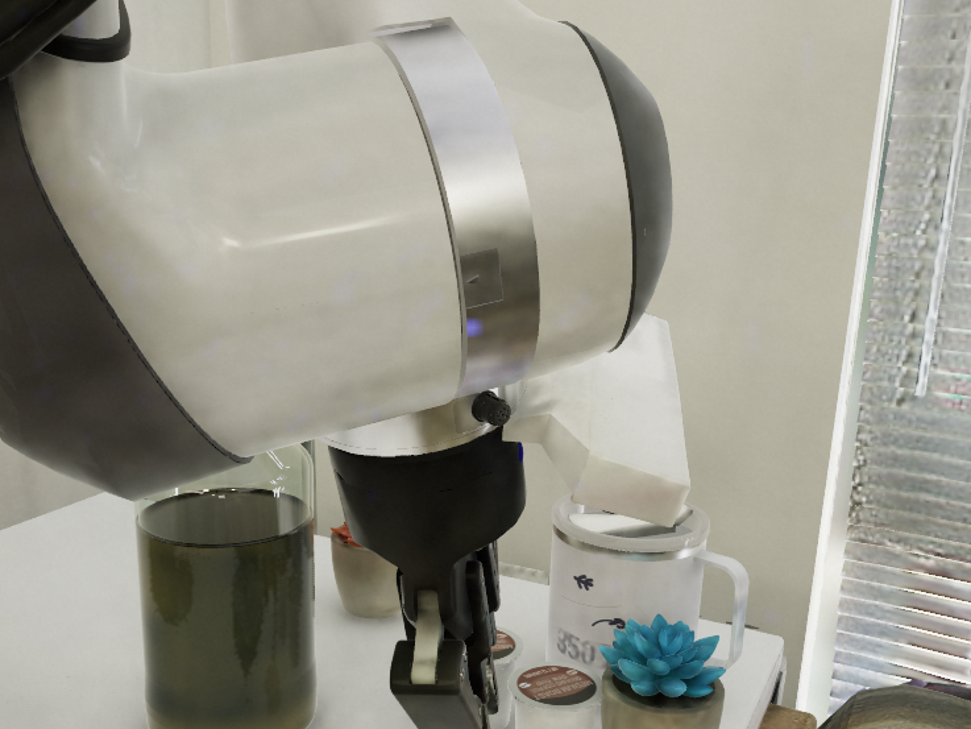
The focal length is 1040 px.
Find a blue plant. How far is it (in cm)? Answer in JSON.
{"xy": [680, 701], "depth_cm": 50.6}
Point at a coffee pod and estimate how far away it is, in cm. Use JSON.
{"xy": [567, 696], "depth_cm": 51.6}
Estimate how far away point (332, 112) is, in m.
0.233
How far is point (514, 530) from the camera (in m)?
1.216
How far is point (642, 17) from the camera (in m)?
1.017
